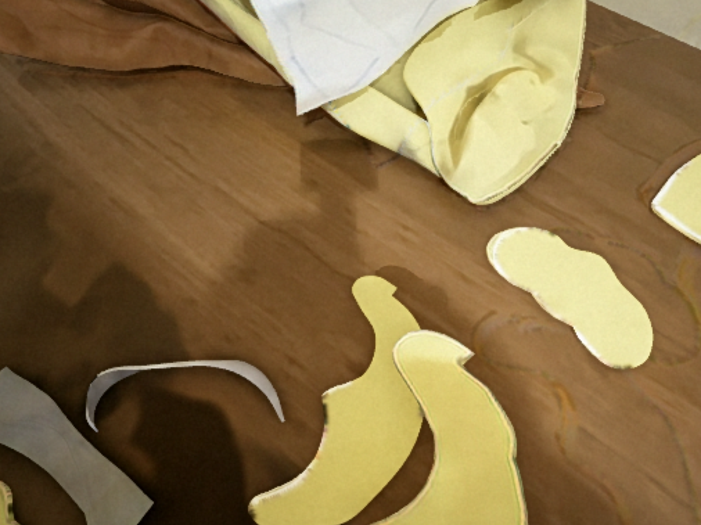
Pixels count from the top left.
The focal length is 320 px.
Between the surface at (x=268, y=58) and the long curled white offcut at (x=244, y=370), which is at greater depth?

The surface at (x=268, y=58)

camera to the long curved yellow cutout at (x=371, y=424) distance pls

14.8 centimetres

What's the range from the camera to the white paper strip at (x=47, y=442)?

16.5 centimetres

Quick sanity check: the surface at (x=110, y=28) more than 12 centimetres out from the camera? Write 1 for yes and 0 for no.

1

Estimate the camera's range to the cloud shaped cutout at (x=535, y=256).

17.7 centimetres

